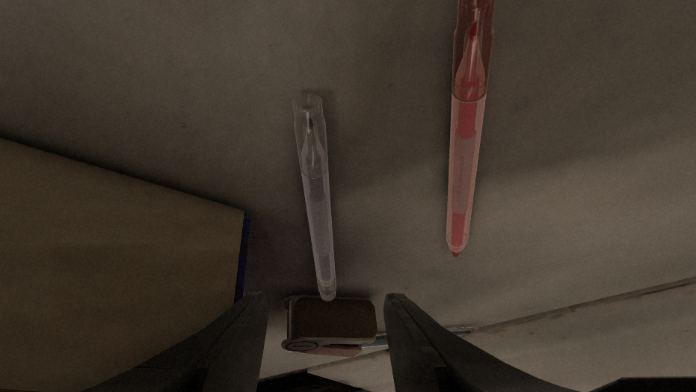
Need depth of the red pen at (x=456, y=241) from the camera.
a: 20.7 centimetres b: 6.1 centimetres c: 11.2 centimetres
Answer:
a
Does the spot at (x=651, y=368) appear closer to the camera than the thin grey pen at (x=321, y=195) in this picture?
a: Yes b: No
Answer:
b
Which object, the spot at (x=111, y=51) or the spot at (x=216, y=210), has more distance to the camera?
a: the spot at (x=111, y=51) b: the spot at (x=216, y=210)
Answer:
b
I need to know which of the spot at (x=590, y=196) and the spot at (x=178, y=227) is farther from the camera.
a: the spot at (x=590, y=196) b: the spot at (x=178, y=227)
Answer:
a
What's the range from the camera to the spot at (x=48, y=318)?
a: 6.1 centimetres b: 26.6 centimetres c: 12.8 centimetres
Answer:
c
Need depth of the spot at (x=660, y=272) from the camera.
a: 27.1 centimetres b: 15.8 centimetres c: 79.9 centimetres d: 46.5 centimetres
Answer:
a
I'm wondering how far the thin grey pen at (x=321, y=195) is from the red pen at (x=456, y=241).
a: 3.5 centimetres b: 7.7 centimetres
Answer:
b
